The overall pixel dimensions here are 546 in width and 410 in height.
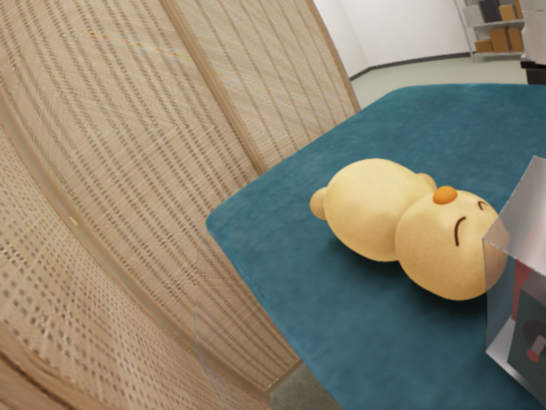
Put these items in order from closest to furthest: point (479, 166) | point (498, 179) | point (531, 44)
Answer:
1. point (498, 179)
2. point (479, 166)
3. point (531, 44)

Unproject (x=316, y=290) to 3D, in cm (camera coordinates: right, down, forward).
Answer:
(4.5, 9.0, 28.5)

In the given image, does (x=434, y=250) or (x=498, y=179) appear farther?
(x=498, y=179)

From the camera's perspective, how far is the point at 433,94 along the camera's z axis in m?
0.587

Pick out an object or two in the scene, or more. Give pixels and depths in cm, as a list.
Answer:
- yellow plush toy (428, 251): 16.8 cm

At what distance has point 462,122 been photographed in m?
0.416

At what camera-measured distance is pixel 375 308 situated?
23.1cm

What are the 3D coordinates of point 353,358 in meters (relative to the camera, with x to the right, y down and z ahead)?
(0.066, 0.125, 0.201)

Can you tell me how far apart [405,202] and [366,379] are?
0.146 meters

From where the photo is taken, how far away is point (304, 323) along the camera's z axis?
0.256 metres

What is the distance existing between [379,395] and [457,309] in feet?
0.309

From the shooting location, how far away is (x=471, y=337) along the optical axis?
160 mm

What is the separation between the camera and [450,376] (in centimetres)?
14.6

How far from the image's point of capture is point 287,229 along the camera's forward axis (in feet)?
1.344

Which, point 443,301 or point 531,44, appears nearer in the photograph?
point 443,301

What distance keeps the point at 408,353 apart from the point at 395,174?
0.152 meters

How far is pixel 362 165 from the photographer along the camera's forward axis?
25.6 centimetres

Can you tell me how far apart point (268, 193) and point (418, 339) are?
0.401 metres
